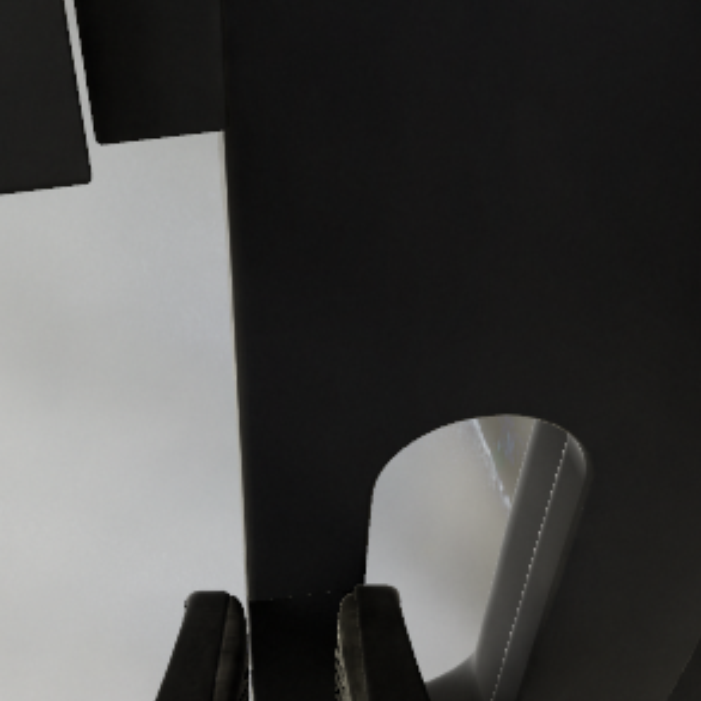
In this picture, how far from the camera is the surface at (582,563) (centimeters)?
Answer: About 12.0cm.
By what amount is the surface at (527,479) deeper than the surface at (584,156) (centimeters)?
Answer: About 5.4cm.
What is the depth value of the surface at (589,56) (centimeters)?
Answer: About 7.7cm.
Give me the range from the camera to the surface at (618,661). (in centimeters)
Answer: About 13.8cm.
distance camera the surface at (309,61)
(in centimeters)
Answer: About 7.2cm.
What is the Euclidean distance between the surface at (584,156) and the surface at (309,61) (centimeters)?
Answer: About 2.4cm.
what is distance of the surface at (570,467) to the camera
(in centimeters)
Answer: About 11.4cm.
What's the length of the vector from the surface at (570,467) to the surface at (527,479) (centimeters)?
Answer: About 2.3cm.
